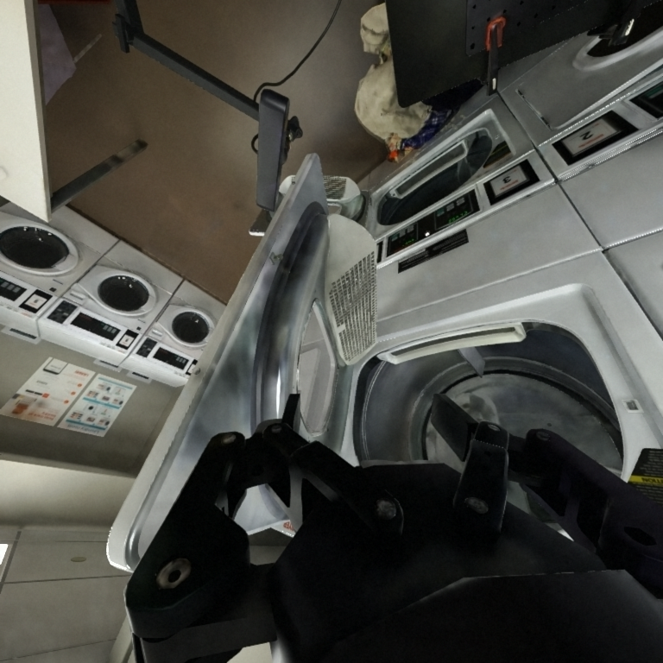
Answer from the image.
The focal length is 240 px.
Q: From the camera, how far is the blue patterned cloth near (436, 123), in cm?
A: 118.1
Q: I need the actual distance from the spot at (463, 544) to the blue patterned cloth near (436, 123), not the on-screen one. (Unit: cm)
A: 164.1
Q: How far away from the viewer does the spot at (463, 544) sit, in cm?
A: 6.0
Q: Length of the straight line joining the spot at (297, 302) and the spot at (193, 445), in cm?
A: 15.1
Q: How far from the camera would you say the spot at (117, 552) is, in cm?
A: 11.3
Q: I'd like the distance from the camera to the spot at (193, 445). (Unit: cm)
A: 14.8
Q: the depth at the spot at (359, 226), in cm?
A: 36.9
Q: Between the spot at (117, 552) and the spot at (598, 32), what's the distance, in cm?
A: 100.9
